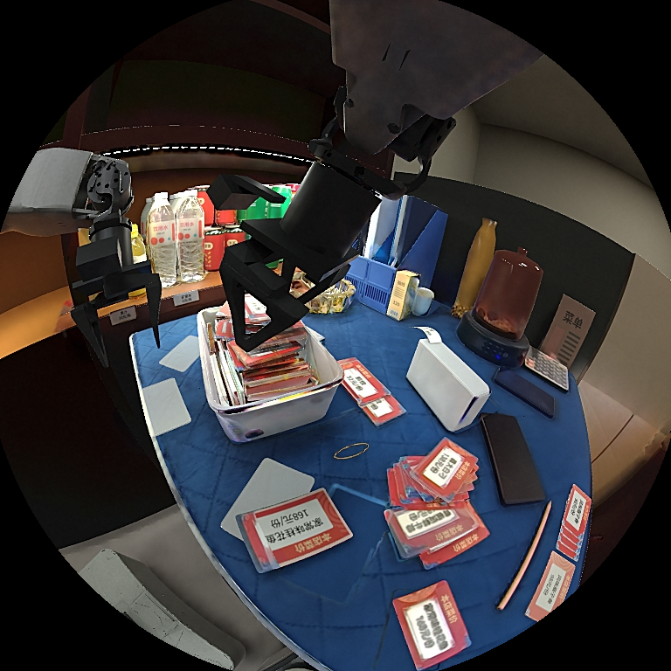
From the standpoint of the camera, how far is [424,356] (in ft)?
1.130

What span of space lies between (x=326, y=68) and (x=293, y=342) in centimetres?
96.1

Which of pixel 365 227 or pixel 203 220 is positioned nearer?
pixel 203 220

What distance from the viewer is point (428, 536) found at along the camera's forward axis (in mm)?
164

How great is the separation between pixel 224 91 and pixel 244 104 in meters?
0.098

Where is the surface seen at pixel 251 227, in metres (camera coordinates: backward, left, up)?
(-0.134, 0.053, 0.067)

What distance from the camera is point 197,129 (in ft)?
0.958

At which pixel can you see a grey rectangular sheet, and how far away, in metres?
(268, 491), 0.197 metres

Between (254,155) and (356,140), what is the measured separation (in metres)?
0.556

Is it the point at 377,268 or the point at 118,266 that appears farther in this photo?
the point at 377,268

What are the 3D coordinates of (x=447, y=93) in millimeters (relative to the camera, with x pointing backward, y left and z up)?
(-56, -47, 101)

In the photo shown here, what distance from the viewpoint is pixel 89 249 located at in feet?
0.387

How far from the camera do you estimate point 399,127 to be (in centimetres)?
9.3

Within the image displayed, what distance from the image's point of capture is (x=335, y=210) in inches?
5.46

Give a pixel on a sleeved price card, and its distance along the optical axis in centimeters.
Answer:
[317,515], 18.1 centimeters

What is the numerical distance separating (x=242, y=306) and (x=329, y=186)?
0.106 meters

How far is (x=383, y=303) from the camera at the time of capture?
1.972 ft

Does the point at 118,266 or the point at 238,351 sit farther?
the point at 238,351

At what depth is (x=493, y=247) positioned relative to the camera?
1.766 feet
